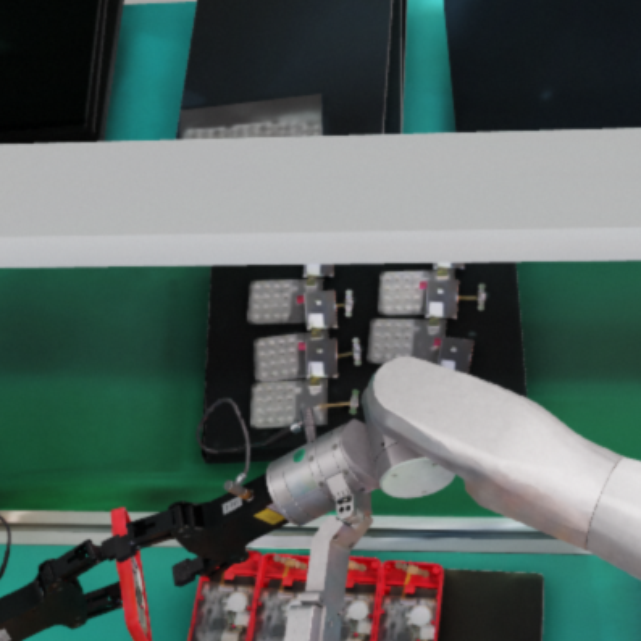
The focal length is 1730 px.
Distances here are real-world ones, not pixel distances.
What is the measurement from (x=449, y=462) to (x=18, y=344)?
88.1 centimetres

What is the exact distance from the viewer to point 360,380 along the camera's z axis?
1.905 m

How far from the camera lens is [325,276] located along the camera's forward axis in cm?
198.0

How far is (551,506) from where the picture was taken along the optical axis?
4.159 feet

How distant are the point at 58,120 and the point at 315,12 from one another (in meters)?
0.355

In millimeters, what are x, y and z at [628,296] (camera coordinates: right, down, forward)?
(346, -27, 1959)

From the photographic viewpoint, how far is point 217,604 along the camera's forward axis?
5.841ft

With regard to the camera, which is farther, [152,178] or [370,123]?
[370,123]

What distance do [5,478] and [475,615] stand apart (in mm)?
553

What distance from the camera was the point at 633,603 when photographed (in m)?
1.754

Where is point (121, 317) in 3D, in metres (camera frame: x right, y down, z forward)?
(-0.234, -0.004, 2.034)

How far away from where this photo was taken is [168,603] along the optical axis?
1.819 metres

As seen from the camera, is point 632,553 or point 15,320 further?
point 15,320

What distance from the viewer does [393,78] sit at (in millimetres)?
2119

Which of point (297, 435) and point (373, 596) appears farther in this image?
point (297, 435)

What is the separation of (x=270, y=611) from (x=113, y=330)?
42.7cm

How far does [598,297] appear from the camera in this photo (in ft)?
6.442
